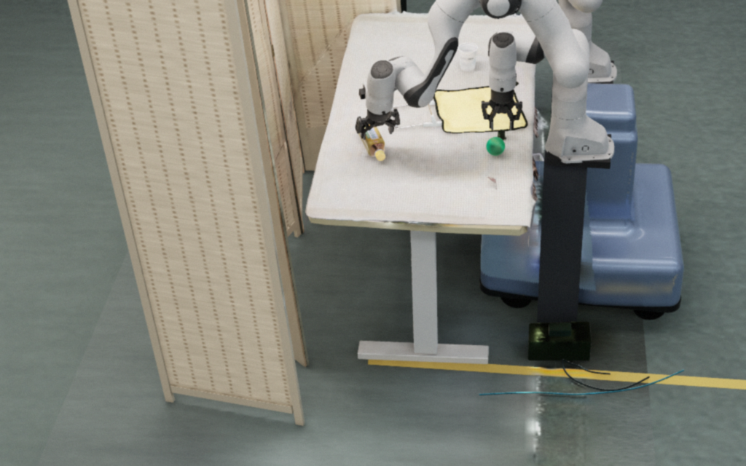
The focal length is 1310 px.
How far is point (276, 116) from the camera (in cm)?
488.9
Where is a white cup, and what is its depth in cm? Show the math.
Position in the image: (466, 51)
Edges: (467, 43), (467, 71)
Size in pixels = 71 - 43 = 28 px
Physical size ≈ 10.3 cm
Depth = focal length × physical size / size in pixels = 1310 × 10.3 / 28 = 481.9 cm
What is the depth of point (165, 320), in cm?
427.7
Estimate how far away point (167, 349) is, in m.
4.357
